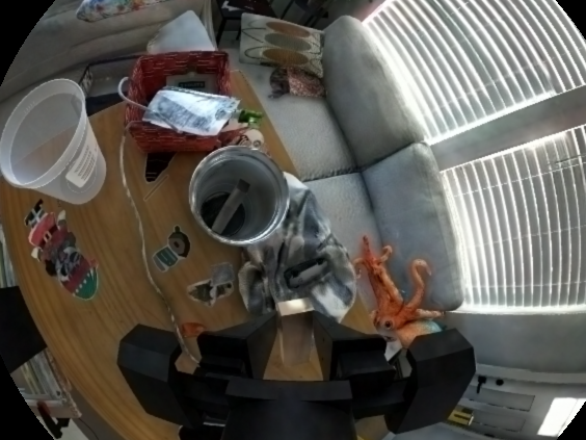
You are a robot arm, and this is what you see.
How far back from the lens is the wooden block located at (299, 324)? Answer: The wooden block located at (299, 324) sits about 15.9 centimeters away.
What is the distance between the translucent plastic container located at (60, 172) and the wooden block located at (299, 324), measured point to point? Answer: About 25.1 centimeters, straight-line.
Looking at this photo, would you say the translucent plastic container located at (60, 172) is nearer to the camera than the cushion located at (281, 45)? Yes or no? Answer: yes
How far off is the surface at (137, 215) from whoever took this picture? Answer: 20.5 centimeters from the camera.
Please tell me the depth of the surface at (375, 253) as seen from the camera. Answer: About 113.5 centimeters from the camera.
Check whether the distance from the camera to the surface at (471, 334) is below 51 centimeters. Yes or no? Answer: no
